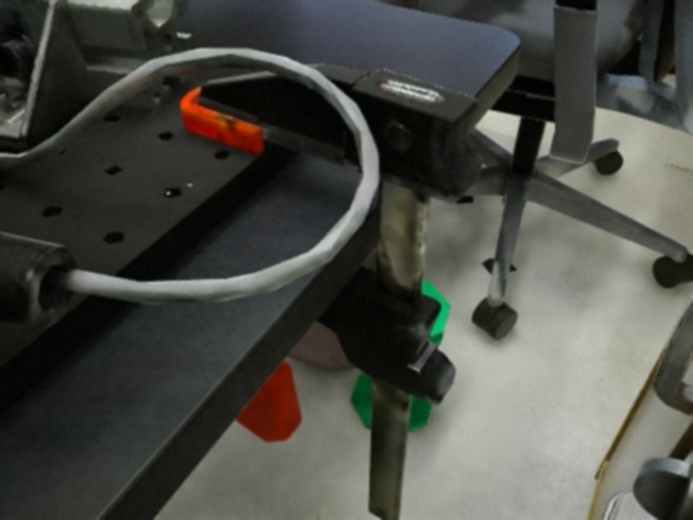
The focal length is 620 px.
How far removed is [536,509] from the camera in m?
0.87

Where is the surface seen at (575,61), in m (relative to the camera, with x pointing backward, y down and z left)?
(-0.817, -0.262, -0.303)

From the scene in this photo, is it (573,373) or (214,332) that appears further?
(573,373)

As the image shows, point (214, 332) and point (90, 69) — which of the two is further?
point (90, 69)

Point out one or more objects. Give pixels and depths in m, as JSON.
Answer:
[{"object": "grey cable", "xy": [98, 287], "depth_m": 0.133}]

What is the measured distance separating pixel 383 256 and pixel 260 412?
0.15 m

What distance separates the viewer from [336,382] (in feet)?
3.37

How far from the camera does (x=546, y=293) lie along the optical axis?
3.910 feet

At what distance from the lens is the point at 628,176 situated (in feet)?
4.92

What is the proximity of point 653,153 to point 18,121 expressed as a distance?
1649 millimetres

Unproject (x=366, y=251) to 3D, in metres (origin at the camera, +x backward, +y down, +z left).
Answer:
(-0.215, -0.003, -0.007)

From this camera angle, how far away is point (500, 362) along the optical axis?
3.488 feet

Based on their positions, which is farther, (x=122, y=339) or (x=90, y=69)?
(x=90, y=69)

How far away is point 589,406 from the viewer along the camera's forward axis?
997 mm

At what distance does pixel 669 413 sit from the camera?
1.819 feet

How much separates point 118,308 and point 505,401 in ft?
3.01

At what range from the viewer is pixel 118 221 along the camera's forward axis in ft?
0.60

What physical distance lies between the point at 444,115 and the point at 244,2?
235 mm
